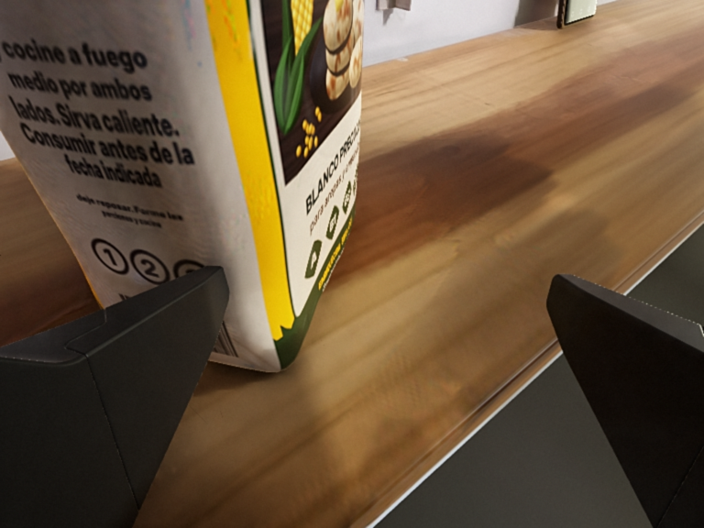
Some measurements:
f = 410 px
Q: Point (693, 96) is how far from the camera?
A: 33 cm
Q: Point (537, 291) is how far from the camera?
A: 17 cm
Q: Point (638, 368) is how far from the camera?
A: 8 cm
Q: Point (78, 294) is how far from the camera?
A: 17 cm
Q: Point (417, 121) is how far from the camera?
A: 30 cm
